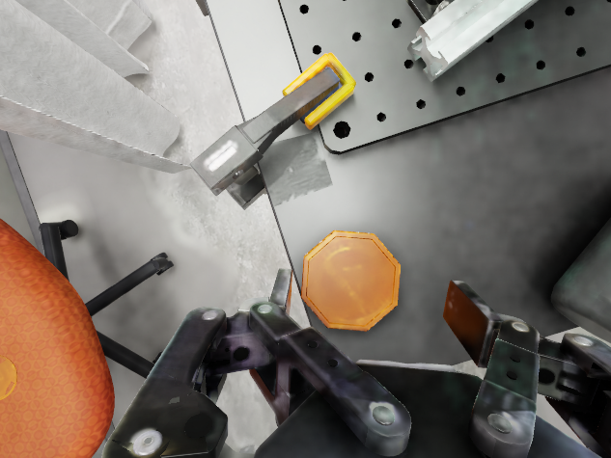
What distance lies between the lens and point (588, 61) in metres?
0.19

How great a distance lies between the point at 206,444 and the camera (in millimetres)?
67

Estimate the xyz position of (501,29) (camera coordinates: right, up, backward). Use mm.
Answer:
(119, 121, -194)

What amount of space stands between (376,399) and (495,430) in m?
0.03

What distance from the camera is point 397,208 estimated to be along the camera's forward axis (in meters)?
0.21

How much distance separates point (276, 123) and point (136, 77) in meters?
1.06

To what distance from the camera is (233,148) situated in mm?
166

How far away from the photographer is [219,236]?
1.03 m

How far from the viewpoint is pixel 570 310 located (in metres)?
0.19

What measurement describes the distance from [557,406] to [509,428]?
0.219ft

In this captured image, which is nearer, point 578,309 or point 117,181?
point 578,309

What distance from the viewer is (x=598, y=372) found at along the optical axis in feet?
0.34

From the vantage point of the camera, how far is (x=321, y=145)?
21.2 cm

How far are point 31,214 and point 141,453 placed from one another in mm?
1275

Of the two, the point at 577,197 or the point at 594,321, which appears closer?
the point at 594,321

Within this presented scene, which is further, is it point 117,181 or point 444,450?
point 117,181

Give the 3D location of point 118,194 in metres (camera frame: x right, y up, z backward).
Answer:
(-0.592, 0.111, -1.022)
